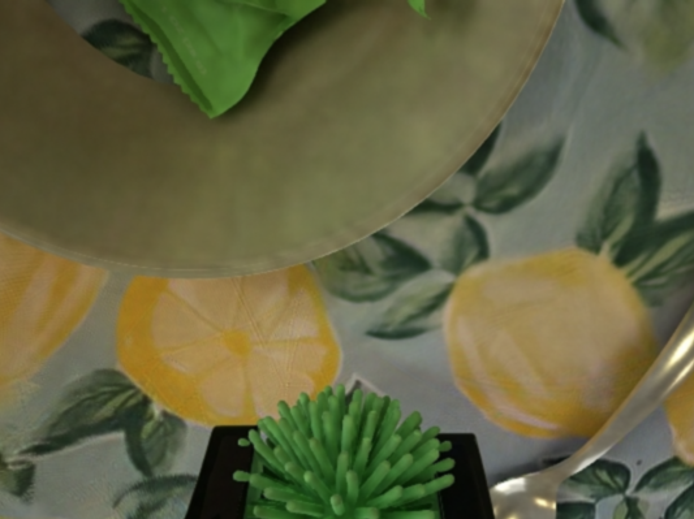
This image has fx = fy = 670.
required lateral move for the silver spoon: right
